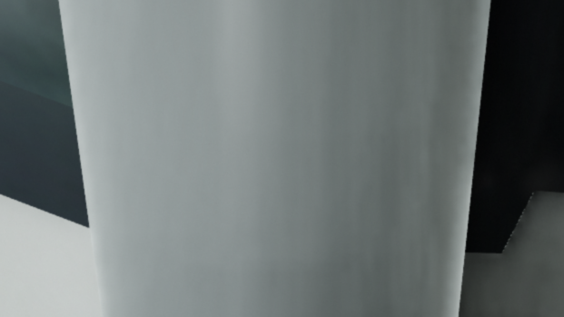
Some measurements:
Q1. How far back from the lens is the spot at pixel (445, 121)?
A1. 3.2 inches

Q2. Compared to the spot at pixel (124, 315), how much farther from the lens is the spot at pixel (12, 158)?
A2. 2.6 inches

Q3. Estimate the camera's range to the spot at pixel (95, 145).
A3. 3.3 inches

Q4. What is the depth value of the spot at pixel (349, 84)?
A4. 2.9 inches

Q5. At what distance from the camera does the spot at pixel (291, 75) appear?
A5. 2.8 inches

